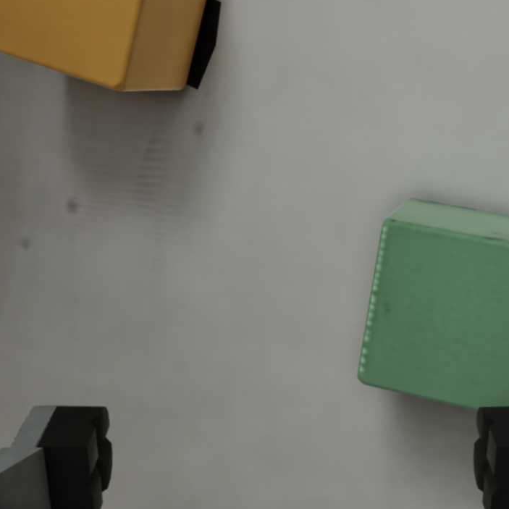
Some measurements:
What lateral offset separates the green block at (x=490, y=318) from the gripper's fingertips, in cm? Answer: right 5.1 centimetres
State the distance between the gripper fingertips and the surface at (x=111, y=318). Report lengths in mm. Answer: 144 millimetres
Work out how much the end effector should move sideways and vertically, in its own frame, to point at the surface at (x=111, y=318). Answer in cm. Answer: left 6.6 centimetres, down 3.3 centimetres
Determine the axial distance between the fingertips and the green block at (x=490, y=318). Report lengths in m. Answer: 0.048 metres
